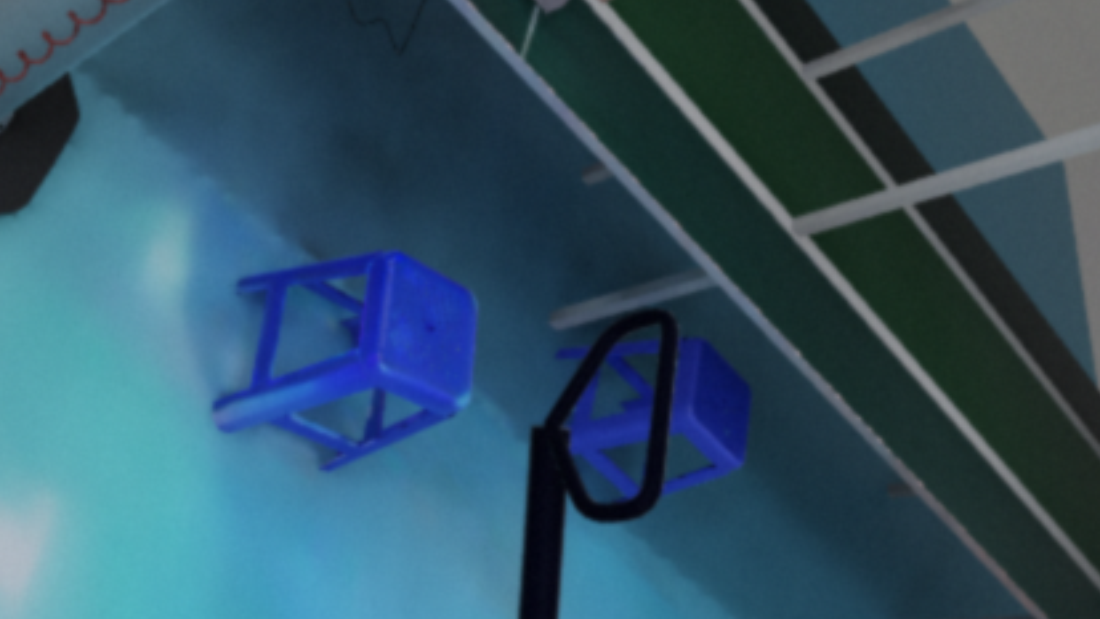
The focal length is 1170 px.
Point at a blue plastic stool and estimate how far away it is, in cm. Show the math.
Pixel: (391, 314)
Opposite edges: (257, 341), (472, 382)
Size in pixels = √((472 - 257)² + (382 - 341)²) = 219 px
True size ≈ 44.6 cm
Depth = focal length · true size / size in pixels = 1170 · 44.6 / 219 = 238.3 cm
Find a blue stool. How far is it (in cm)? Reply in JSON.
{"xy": [705, 423], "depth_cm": 288.9}
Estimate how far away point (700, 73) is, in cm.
269.8
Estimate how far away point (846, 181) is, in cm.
312.8
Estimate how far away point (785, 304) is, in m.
2.654
